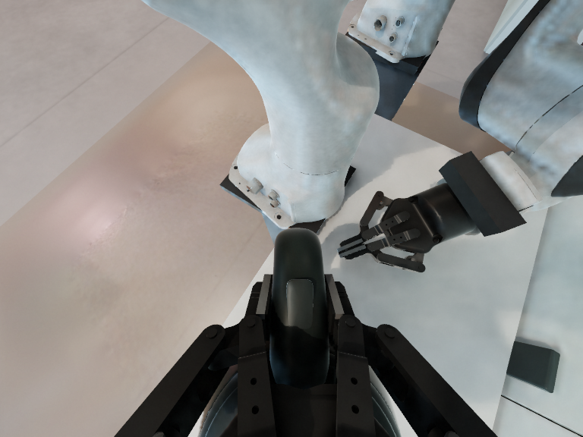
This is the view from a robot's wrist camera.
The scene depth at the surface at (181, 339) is 98.8 centimeters.
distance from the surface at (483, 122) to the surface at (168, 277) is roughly 127.8 centimeters
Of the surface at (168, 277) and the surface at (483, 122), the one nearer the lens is the surface at (483, 122).
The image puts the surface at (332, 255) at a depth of 36.7 centimeters.
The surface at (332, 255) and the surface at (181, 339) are 100.2 centimeters apart.
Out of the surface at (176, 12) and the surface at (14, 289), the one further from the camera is the surface at (14, 289).
